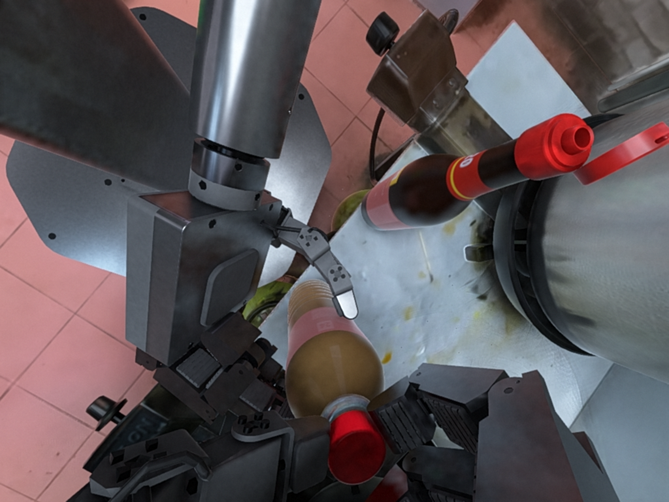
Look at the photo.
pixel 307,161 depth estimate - 20.7 inches
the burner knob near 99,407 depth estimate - 11.0 inches
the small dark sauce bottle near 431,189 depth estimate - 8.1 inches
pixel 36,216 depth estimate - 17.7 inches
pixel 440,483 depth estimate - 3.8 inches
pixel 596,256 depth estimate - 9.1 inches
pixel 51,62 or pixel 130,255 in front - pixel 130,255
